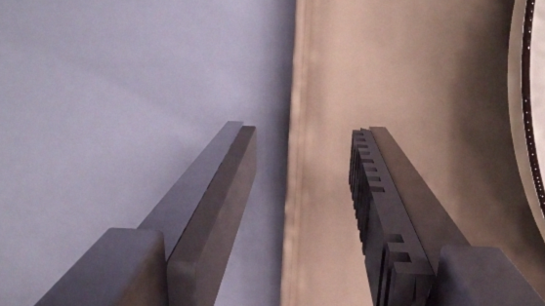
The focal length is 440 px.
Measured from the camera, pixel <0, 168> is 0.108 metres away.
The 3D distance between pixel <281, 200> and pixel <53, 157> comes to 0.059 metres.
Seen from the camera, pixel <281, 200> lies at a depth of 0.118 metres.
